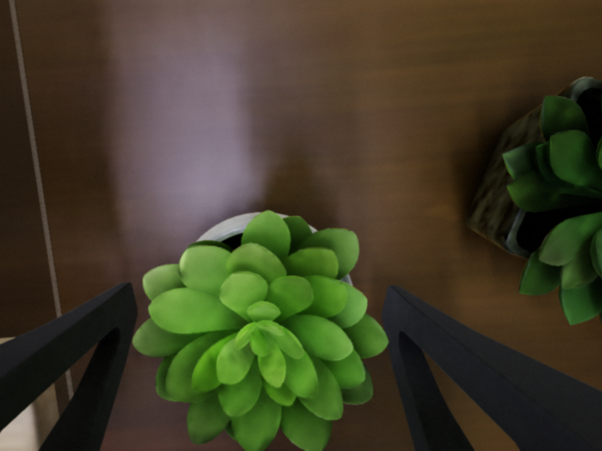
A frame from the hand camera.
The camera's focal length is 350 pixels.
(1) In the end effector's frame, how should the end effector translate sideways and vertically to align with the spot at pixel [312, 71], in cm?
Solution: Right 2.0 centimetres; up 6.4 centimetres
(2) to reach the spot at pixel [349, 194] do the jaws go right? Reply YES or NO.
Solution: YES
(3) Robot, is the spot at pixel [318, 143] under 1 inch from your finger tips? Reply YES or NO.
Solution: NO
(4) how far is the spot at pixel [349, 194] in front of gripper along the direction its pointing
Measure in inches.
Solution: 1.6 inches
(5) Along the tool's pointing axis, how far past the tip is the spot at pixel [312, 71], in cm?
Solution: 6.2 centimetres
